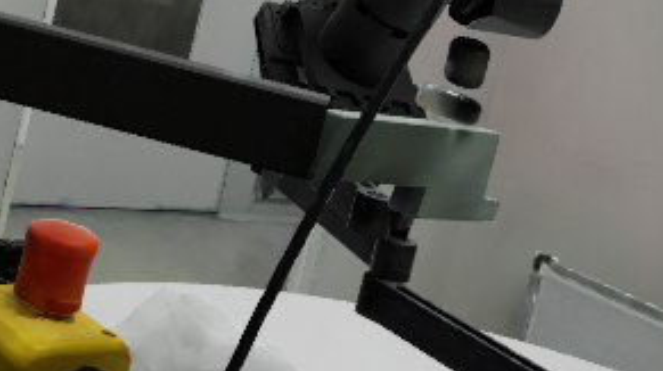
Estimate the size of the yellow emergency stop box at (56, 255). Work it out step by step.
Real span ≈ 4.6 cm
Edge pixels: (41, 309), (67, 221)
Span in the image = √((67 - 41)² + (309 - 221)²) = 92 px
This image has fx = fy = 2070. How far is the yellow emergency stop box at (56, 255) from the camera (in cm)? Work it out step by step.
Depth = focal length · real span / span in the image = 2070 · 4.6 / 92 = 103.5 cm
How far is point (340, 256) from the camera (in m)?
2.94
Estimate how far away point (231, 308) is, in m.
1.84
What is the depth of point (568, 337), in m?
2.86
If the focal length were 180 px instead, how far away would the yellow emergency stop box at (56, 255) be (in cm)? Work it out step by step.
Depth = focal length · real span / span in the image = 180 · 4.6 / 92 = 9.0 cm
